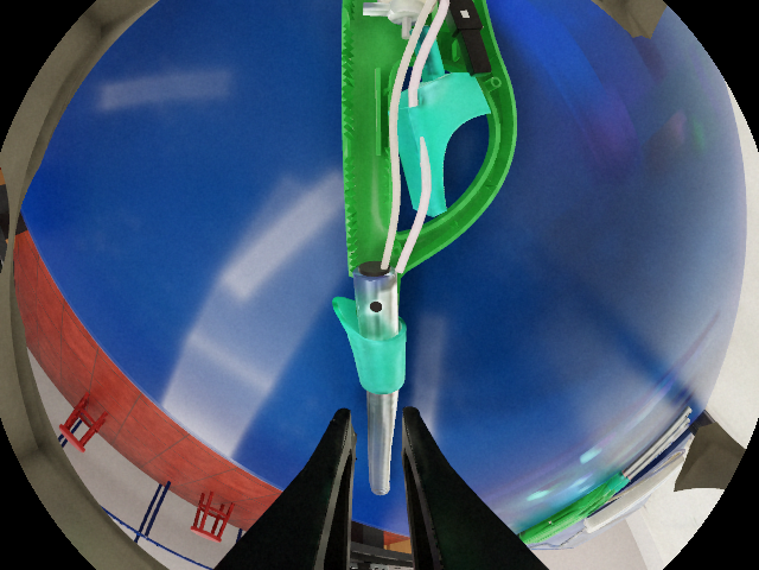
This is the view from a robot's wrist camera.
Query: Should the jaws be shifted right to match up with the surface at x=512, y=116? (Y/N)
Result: Y
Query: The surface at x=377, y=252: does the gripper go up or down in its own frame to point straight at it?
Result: up
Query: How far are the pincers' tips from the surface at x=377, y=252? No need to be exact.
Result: approx 0.06m
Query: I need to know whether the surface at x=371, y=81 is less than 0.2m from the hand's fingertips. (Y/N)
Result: Y
